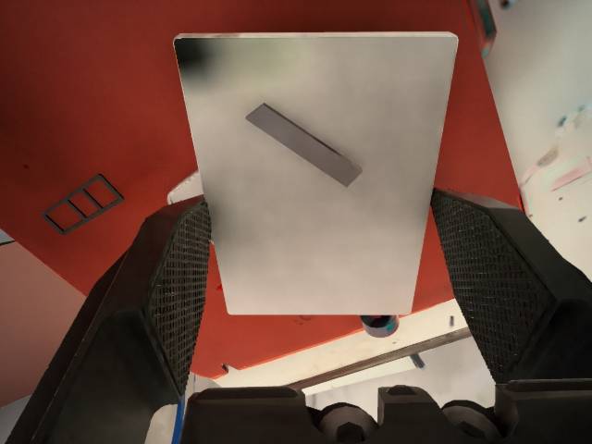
So how far away from us is the off-white rectangular slab at pixel x=289, y=242 in this picture (centimetres)?
10.8 centimeters
How far is the spot at pixel x=381, y=139 from me, looking through this camera (centimetres)?
8.9 centimeters
Is the spot at pixel x=13, y=262 or is the spot at pixel x=180, y=441 the farther one from the camera?
The spot at pixel x=13, y=262
From the viewpoint of this shot, is the spot at pixel x=437, y=210 under 6.3 centimeters away? Write 1 for yes and 0 for no.
0
Camera-to-spot at pixel x=249, y=46 range (centimetres)?
7.7 centimeters
What's the distance between the spot at pixel x=194, y=166 and the off-white rectangular slab at pixel x=289, y=242 (centimetres)?
5.8 centimeters
